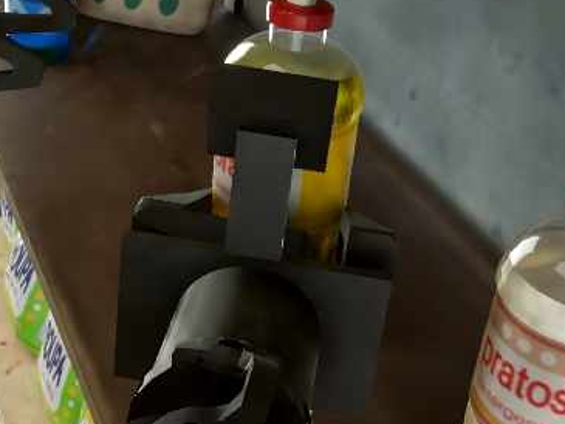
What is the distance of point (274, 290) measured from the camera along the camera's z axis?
39.1cm

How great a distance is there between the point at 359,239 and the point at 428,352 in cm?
26.2

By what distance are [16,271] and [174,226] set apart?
2.551 feet

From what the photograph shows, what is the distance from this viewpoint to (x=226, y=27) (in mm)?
1111

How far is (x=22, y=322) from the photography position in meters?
1.128

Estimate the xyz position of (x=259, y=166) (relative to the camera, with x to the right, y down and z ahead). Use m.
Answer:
(-0.008, -0.016, 0.364)

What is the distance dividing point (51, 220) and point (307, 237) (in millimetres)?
367

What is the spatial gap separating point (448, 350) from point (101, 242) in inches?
9.58

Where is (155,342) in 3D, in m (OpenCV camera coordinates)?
(-0.050, 0.051, 0.421)

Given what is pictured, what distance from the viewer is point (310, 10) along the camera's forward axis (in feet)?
1.428

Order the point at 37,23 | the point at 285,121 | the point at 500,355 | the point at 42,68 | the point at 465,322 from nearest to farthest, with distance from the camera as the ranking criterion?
1. the point at 285,121
2. the point at 500,355
3. the point at 42,68
4. the point at 37,23
5. the point at 465,322

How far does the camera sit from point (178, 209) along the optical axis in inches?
16.69

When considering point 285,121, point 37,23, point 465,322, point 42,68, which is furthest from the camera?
point 465,322

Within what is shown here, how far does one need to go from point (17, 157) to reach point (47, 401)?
1.012ft

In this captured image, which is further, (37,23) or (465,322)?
(465,322)

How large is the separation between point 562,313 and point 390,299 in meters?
0.350

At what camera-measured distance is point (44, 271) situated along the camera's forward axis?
691mm

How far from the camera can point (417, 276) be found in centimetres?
73.9

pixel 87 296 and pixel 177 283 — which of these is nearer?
pixel 177 283

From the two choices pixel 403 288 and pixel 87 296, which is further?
pixel 403 288

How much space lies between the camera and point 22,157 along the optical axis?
32.19 inches

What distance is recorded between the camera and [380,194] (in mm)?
836

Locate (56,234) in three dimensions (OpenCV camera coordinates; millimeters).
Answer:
(-153, 15, 730)
